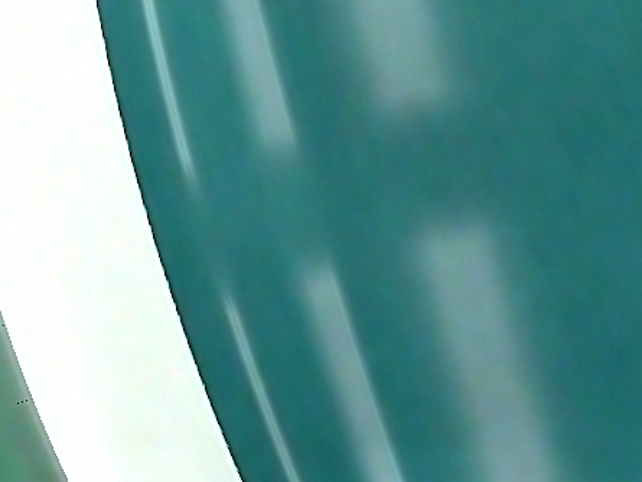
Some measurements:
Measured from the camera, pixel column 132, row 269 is 13.1 centimeters away.
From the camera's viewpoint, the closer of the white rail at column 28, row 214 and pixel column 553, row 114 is pixel column 553, row 114.
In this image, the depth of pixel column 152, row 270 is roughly 13.0 centimeters.
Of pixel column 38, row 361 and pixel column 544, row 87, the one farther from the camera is pixel column 38, row 361.
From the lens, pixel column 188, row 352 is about 13.1 centimeters away.
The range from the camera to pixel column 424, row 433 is 12.7 centimeters.
